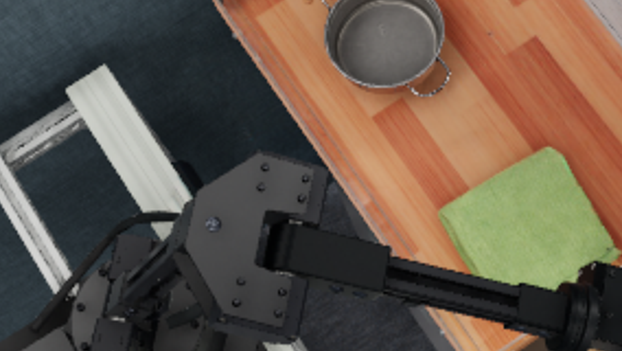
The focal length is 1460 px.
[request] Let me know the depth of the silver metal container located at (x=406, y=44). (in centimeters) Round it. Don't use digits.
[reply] One hundred twenty-two centimetres
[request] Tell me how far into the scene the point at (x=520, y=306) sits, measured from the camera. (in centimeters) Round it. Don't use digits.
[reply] Eighty-four centimetres
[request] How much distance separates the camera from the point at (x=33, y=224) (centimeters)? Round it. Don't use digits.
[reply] One hundred twenty-one centimetres
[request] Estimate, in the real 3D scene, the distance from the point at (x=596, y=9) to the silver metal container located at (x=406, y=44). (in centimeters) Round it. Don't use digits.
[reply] Sixteen centimetres
